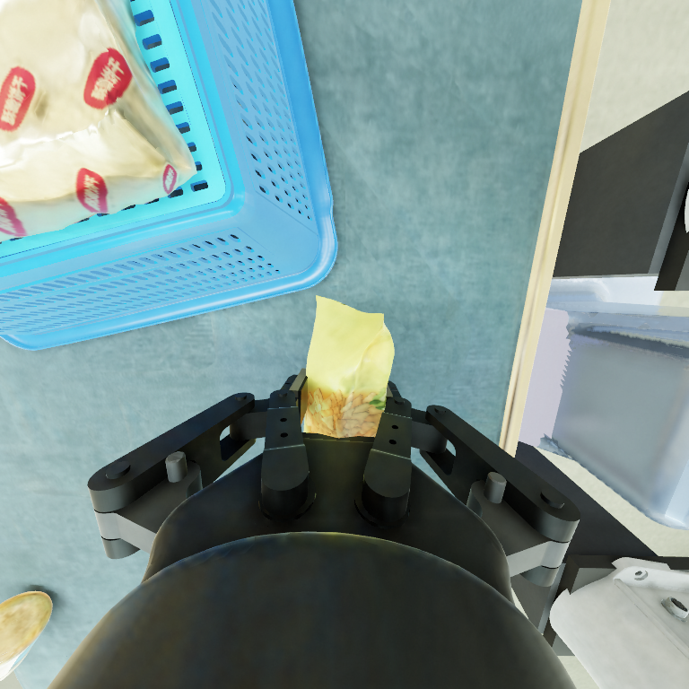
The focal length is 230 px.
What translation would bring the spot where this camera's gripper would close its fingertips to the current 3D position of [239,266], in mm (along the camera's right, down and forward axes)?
(-74, -85, 9)

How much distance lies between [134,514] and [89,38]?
138mm

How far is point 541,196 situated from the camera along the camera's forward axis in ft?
0.633

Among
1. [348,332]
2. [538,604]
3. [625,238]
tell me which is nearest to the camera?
[348,332]

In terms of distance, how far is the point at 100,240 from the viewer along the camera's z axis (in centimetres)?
11.1

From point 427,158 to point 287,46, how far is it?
0.429ft

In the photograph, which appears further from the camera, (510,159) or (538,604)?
(538,604)

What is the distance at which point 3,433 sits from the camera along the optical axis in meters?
0.263

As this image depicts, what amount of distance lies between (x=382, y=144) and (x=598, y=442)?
1.461 feet

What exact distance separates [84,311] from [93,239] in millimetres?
127

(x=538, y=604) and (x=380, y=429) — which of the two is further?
(x=538, y=604)

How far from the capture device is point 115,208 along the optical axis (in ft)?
0.328

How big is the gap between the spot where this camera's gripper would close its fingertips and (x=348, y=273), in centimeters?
11.0

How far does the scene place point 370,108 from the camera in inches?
7.10

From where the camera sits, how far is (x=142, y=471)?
0.214ft

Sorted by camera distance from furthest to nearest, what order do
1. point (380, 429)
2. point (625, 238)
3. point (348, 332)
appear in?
point (625, 238), point (348, 332), point (380, 429)

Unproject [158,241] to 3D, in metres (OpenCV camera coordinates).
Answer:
(-0.094, -0.052, 0.116)

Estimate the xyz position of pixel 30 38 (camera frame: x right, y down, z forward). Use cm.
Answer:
(-9.2, -9.0, 6.7)

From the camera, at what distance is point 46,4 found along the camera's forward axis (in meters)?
0.066

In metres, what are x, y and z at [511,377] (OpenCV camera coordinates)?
(0.175, 0.034, 0.240)

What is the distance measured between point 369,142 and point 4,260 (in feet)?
0.768

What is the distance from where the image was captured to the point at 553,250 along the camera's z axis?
209 millimetres

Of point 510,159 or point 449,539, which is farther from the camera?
point 510,159

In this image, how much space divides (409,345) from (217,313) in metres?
0.191

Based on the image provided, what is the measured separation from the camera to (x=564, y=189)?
0.646ft

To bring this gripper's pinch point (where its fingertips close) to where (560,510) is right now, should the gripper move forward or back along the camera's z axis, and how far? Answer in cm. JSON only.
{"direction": "back", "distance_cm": 9.4}

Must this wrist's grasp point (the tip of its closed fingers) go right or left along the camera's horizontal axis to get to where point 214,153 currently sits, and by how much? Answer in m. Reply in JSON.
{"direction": "left", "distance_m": 0.055}
